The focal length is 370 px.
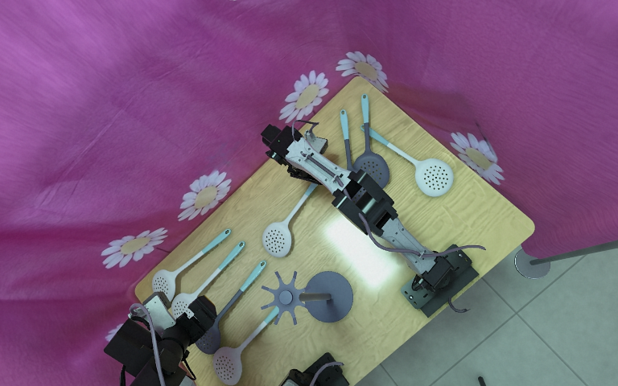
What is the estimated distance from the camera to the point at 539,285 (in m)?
1.608

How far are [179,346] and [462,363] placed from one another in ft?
4.450

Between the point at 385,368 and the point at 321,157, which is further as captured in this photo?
the point at 385,368

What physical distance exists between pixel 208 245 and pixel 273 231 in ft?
0.769

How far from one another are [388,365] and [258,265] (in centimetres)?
91.6

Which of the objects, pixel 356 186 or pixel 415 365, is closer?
pixel 356 186

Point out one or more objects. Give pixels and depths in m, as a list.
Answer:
- dark grey utensil rack (328, 288): 1.094 m
- skimmer (345, 124): 1.196 m

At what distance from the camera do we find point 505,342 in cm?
158.7

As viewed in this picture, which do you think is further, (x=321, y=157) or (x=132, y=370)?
(x=321, y=157)

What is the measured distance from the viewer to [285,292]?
704 mm

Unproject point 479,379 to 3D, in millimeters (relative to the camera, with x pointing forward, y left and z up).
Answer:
(1554, -709, -779)

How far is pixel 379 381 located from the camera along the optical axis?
1672 mm

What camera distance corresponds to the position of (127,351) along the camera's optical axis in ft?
2.072

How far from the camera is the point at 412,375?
1.645 meters

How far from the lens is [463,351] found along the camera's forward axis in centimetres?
161.9

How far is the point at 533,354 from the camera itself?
5.095ft

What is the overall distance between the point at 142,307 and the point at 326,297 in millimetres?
512

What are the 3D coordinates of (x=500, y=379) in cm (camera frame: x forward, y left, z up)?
(156.0, -80.2, -77.8)
